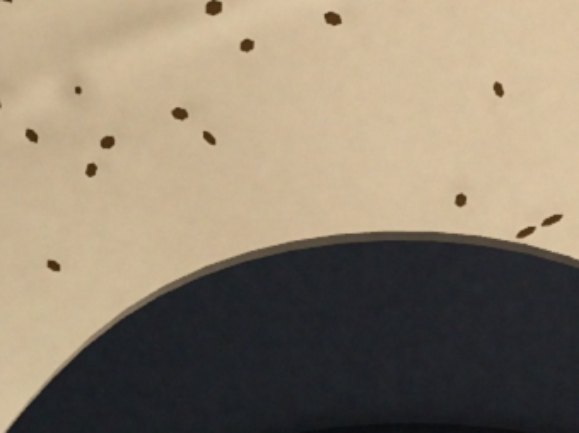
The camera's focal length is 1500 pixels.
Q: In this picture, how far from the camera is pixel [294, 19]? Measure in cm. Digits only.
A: 18.6
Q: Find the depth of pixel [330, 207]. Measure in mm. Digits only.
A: 204
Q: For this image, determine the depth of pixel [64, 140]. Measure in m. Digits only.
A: 0.201
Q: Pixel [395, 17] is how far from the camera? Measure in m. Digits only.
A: 0.185
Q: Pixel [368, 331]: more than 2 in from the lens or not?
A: yes
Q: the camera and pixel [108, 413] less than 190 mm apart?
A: yes
